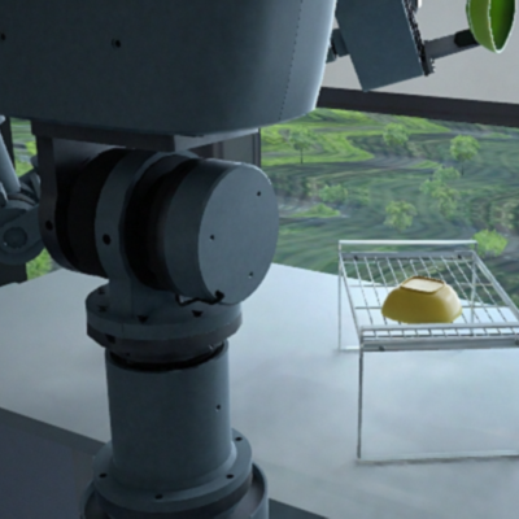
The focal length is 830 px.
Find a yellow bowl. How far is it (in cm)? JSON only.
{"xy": [417, 301], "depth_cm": 100.5}
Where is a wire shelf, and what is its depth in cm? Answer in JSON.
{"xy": [491, 343], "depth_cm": 96.3}
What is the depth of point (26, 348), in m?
1.29
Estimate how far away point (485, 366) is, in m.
1.25
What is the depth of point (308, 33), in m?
0.57
